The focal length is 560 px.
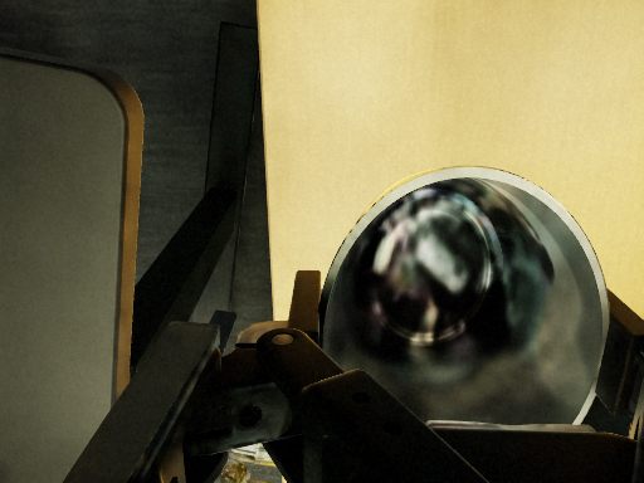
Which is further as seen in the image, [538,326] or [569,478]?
[538,326]

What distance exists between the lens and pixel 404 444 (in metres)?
0.083

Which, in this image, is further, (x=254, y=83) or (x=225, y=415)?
(x=254, y=83)

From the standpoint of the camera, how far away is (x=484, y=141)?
0.263 meters

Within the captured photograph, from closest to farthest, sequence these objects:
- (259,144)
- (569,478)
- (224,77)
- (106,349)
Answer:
1. (569,478)
2. (106,349)
3. (224,77)
4. (259,144)

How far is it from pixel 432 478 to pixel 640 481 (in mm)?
29

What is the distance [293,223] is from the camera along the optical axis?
0.923 feet

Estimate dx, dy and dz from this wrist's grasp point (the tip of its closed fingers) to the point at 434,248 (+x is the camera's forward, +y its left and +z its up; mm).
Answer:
(21, -3, 13)

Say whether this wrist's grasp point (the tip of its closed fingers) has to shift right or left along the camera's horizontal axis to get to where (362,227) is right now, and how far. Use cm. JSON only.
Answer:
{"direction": "left", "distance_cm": 2.6}

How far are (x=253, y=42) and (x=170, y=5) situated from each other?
6.23 inches

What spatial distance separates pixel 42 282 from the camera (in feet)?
0.611

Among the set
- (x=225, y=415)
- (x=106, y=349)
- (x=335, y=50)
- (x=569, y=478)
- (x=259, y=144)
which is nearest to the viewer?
(x=569, y=478)

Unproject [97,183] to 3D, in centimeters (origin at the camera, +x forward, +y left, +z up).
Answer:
(17.3, 7.0, 1.8)

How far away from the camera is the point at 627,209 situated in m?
0.272

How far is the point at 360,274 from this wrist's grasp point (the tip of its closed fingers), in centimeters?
3.1

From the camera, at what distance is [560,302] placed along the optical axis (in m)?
0.157

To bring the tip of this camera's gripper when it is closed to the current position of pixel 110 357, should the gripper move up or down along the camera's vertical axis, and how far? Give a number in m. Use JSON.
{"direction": "down", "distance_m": 0.026}

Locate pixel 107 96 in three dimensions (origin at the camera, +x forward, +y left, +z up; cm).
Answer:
(16.3, 6.3, 4.3)

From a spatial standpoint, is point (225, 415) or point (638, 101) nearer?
point (225, 415)

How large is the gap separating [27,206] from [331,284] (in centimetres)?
10.7

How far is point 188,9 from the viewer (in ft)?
3.056

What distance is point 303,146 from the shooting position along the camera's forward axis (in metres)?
0.267

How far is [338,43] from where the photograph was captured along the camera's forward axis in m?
0.250

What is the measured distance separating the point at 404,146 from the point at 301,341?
16.8cm

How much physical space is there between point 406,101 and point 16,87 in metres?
0.161

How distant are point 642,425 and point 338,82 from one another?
0.659 ft

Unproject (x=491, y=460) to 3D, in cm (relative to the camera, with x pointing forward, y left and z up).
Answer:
(8.8, -2.7, -3.5)
